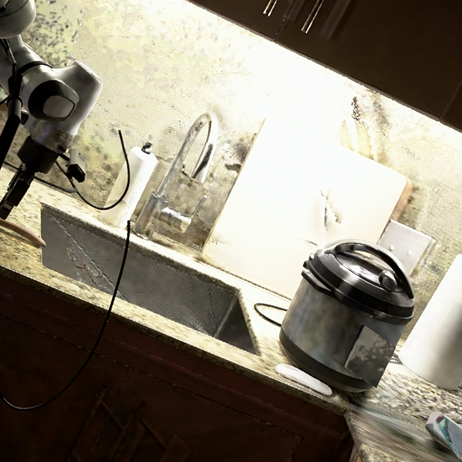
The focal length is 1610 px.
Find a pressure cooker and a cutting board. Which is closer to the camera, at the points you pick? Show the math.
Pressure cooker: pixel (329, 308), depth ≈ 338.0 cm
Cutting board: pixel (270, 228), depth ≈ 380.1 cm
Depths: 338.0 < 380.1
Closer: pressure cooker
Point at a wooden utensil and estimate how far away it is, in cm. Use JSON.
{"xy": [7, 225], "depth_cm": 333.6}
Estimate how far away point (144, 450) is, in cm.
337.4
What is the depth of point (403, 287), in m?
3.435
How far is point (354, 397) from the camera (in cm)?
344.6
